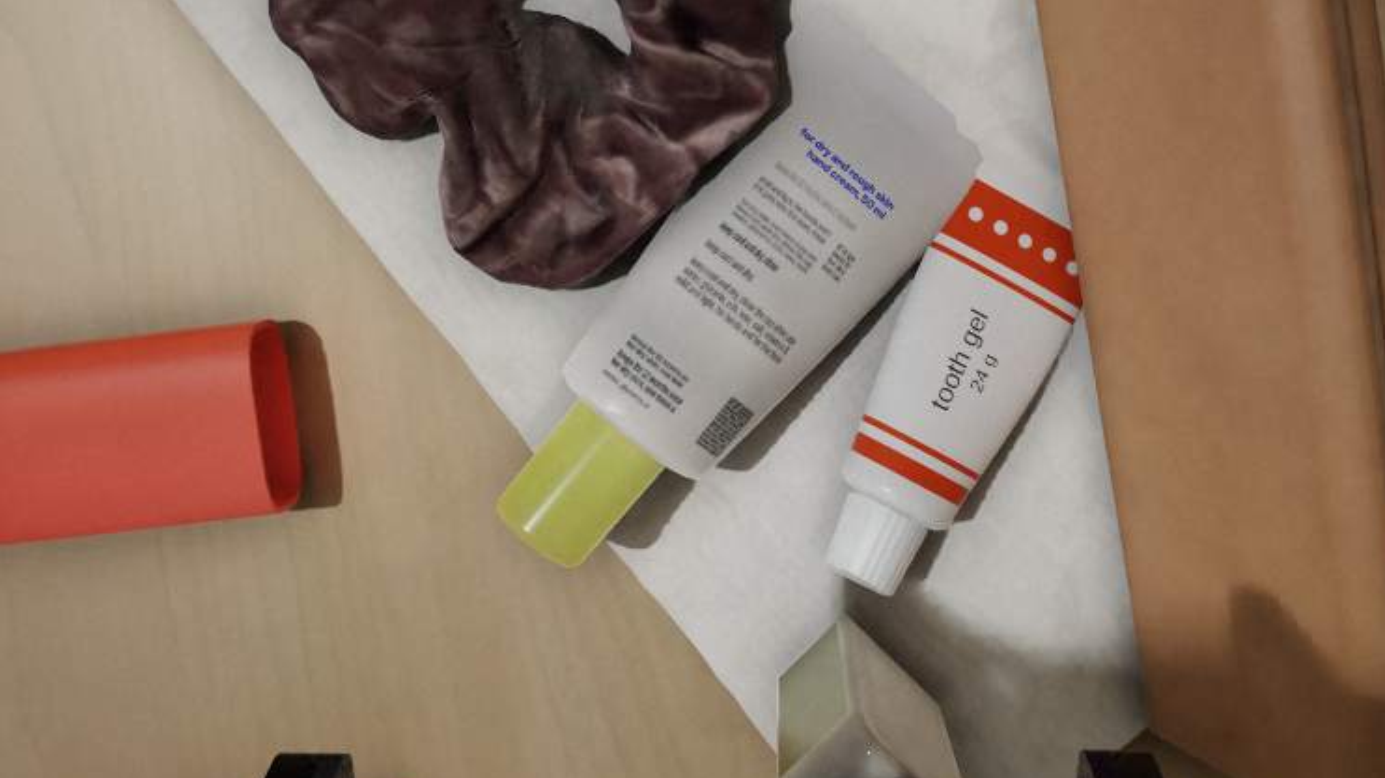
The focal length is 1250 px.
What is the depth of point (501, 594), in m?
0.27
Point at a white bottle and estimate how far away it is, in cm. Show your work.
Position in the image: (741, 331)
Endpoints: (639, 447), (906, 73)
Apparent span = sqrt((906 - 639)^2 + (447 - 73)^2) = 460 px
Actual span ≈ 9.5 cm
Depth = focal length * actual span / apparent span = 1250 * 9.5 / 460 = 25.8 cm
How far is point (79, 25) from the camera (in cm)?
26.3
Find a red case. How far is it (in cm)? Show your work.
Position in the image: (111, 418)
Endpoints: (41, 345), (63, 539)
Apparent span = sqrt((63 - 41)^2 + (539 - 345)^2) = 195 px
Actual span ≈ 4.0 cm
Depth = focal length * actual span / apparent span = 1250 * 4.0 / 195 = 25.6 cm
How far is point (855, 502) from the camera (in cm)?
25.2
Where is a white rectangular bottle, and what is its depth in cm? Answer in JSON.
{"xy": [827, 709], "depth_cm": 23.1}
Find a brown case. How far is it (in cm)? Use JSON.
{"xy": [1257, 45], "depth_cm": 20.4}
